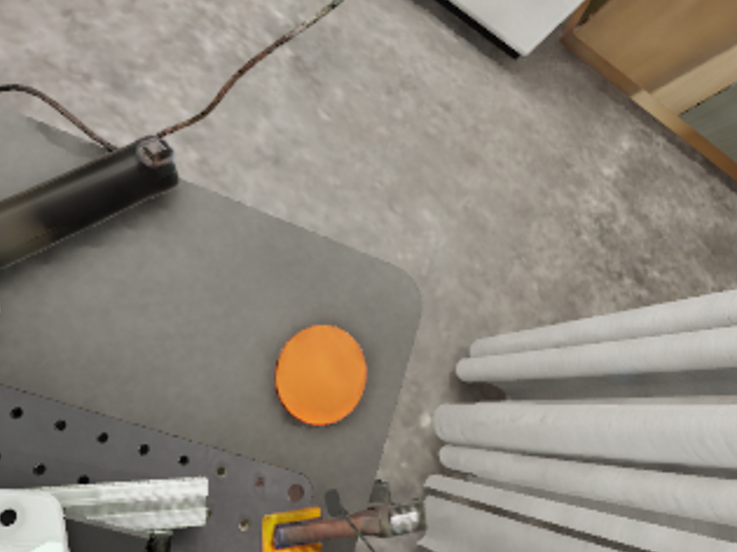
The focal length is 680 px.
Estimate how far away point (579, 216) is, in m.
1.74
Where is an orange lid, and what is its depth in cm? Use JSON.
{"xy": [317, 356], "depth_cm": 49.2}
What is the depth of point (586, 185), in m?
1.78
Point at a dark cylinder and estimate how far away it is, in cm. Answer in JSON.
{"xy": [10, 228], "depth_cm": 41.2}
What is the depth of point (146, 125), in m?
1.40
